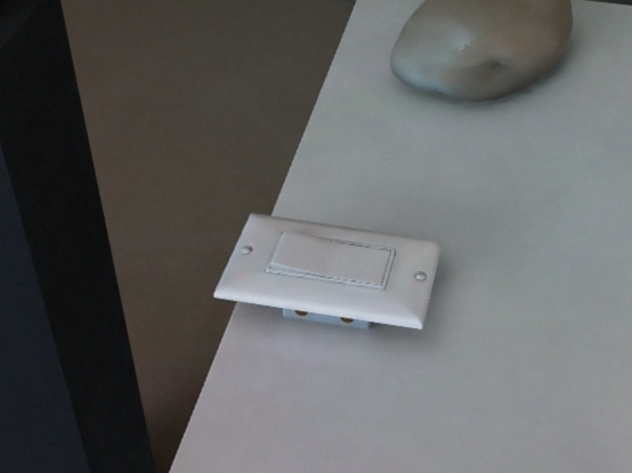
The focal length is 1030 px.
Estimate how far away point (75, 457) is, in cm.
107.7
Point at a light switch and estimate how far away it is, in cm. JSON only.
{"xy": [314, 288], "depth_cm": 56.3}
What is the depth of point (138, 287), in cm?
167.0
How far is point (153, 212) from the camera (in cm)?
180.9
